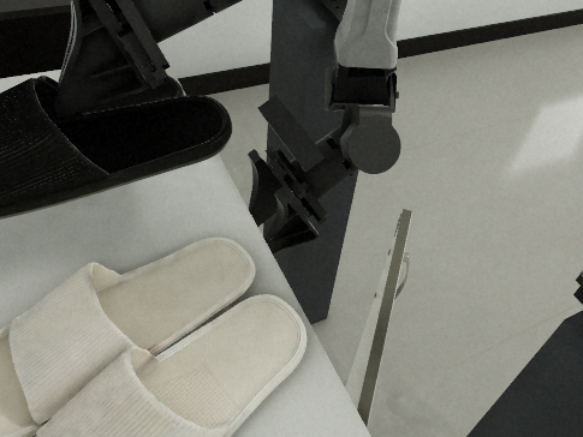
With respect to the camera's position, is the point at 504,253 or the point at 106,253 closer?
the point at 106,253

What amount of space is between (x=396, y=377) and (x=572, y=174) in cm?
115.5

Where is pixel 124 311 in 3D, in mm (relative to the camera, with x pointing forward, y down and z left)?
(491, 81, 144)

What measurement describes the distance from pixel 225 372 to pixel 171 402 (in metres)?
0.047

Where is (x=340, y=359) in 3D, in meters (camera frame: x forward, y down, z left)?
(1.441, 0.376, -0.133)

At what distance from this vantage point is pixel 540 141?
83.15 inches

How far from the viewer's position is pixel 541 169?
6.549 ft

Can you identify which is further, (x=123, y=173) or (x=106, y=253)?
(x=106, y=253)

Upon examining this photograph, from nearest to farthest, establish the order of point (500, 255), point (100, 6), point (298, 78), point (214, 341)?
point (100, 6) < point (214, 341) < point (298, 78) < point (500, 255)

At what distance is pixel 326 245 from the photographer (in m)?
1.237

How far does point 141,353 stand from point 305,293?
93.9cm

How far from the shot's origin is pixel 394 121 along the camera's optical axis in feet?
6.968

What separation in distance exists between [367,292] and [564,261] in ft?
2.262

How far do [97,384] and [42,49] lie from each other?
2.113 ft

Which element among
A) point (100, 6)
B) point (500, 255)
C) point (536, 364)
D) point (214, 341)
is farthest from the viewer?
point (500, 255)

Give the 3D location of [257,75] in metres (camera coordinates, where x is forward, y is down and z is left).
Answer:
(2.175, -0.573, 0.130)

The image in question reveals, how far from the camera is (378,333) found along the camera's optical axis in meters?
0.514

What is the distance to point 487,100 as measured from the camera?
227.1 centimetres

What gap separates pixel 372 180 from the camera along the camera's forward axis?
1895mm

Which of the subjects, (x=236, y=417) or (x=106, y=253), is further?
(x=106, y=253)

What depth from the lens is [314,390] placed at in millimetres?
460

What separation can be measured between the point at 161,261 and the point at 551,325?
4.530 feet

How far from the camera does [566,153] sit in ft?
6.804
